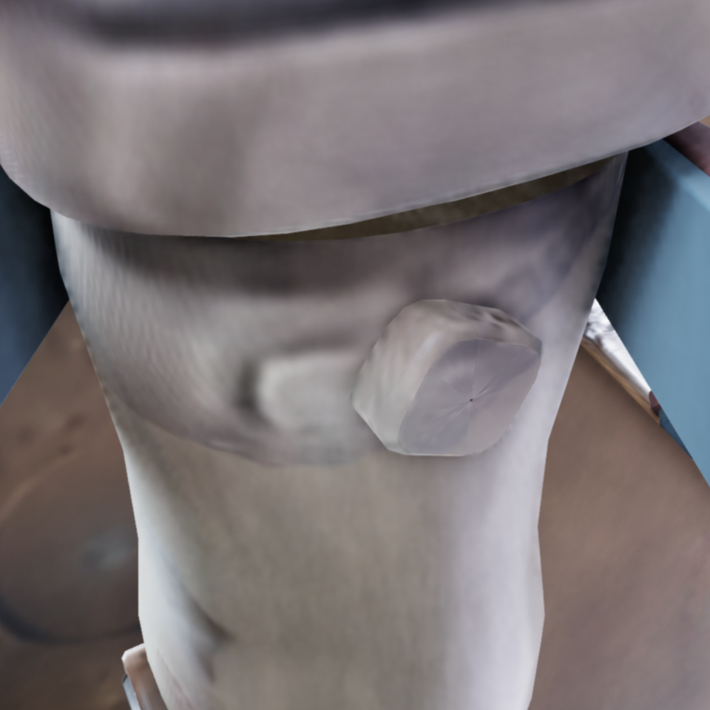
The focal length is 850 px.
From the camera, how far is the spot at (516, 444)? about 8.8 centimeters
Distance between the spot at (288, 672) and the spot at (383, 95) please about 7.3 centimeters
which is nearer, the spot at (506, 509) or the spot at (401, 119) the spot at (401, 119)
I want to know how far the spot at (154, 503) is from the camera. about 9.6 centimeters
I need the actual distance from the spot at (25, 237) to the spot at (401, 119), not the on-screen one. about 4.6 centimeters
